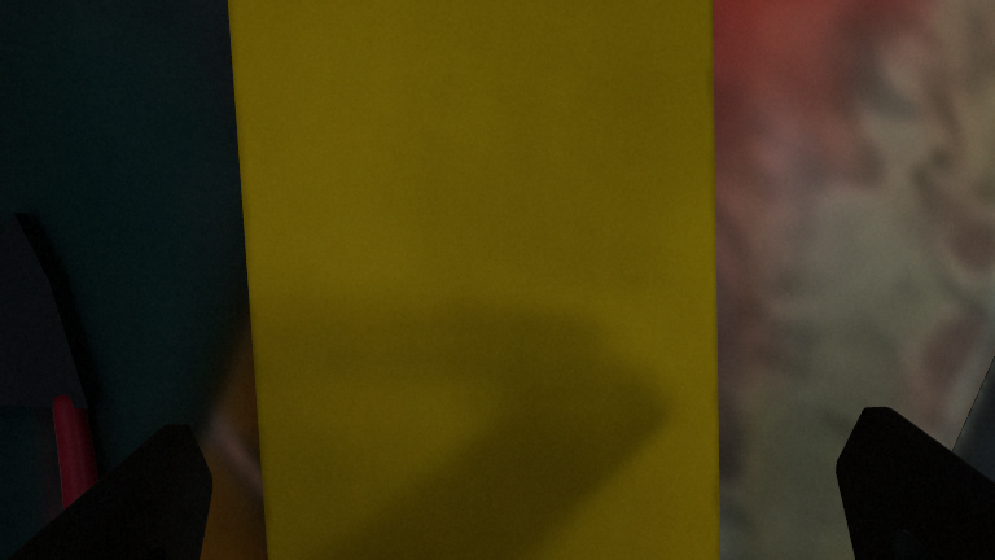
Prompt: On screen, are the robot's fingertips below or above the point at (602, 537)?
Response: above

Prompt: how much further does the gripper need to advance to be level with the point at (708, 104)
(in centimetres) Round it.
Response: 4 cm

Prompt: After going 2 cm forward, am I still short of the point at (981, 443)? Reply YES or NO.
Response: YES

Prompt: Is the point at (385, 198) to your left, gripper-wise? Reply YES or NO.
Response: YES

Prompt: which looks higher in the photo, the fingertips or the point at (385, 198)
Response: the point at (385, 198)

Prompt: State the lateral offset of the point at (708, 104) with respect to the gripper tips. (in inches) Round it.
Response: right by 1 in

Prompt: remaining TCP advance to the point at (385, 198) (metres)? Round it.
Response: 0.03 m

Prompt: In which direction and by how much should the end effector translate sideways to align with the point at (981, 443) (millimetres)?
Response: right by 105 mm

